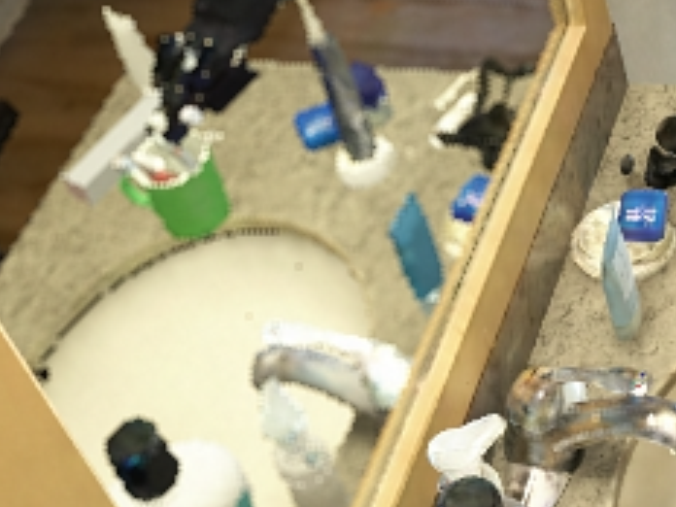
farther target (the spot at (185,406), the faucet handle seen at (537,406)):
The faucet handle seen at (537,406)
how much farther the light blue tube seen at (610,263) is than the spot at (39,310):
52 cm
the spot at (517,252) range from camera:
137 cm
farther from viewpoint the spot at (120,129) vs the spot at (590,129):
The spot at (590,129)
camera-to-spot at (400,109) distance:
117 cm
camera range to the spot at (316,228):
107 cm
